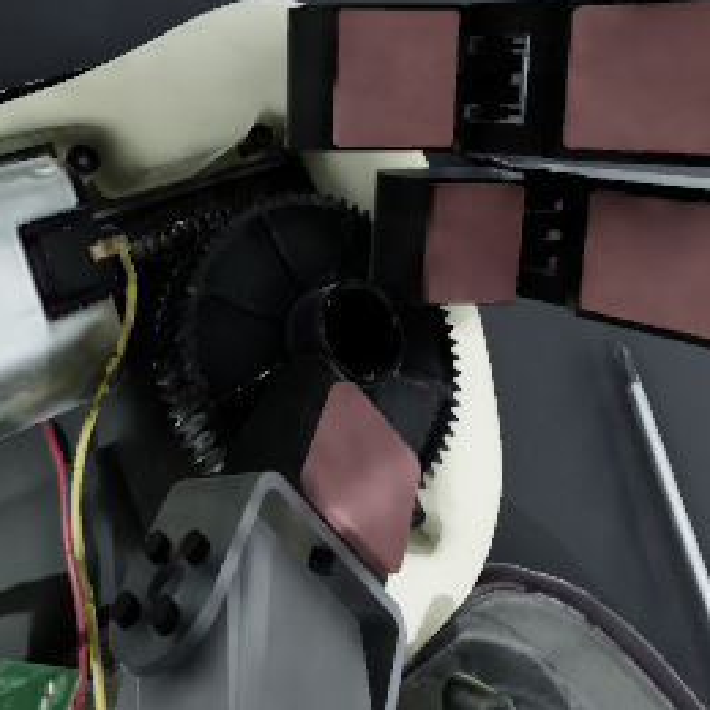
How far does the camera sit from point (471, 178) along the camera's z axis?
12.4cm

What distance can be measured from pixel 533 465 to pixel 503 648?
75 mm

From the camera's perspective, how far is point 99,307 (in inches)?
4.24

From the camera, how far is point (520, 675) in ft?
0.625

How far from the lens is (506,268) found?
0.433 feet

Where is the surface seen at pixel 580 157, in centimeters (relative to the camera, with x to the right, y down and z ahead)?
(3.7, -3.6, 11.2)

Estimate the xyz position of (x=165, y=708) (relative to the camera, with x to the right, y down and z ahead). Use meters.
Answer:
(-0.023, 0.037, 0.082)

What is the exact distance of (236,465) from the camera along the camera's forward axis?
10.8 centimetres

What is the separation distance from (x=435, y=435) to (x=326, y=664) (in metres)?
0.058

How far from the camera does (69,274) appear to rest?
10.3 cm

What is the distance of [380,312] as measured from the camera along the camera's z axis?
131mm

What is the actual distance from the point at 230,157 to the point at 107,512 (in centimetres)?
9.6

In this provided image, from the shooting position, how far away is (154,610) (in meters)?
0.083

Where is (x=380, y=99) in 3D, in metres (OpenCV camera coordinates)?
(0.005, -0.045, 0.102)

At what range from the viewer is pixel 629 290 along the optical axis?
130 mm
